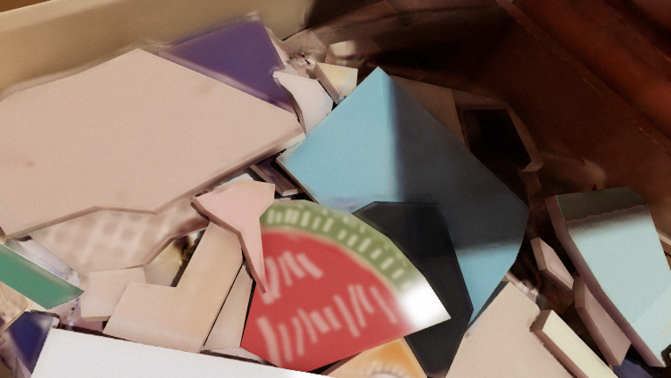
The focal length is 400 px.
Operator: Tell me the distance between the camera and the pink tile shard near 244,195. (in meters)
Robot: Roughly 0.149m from the viewpoint.
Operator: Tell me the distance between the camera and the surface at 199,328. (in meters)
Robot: Roughly 0.135m from the viewpoint.
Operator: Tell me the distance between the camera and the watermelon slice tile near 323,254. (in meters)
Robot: Roughly 0.152m from the viewpoint.
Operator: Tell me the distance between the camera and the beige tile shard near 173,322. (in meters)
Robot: Roughly 0.134m from the viewpoint.
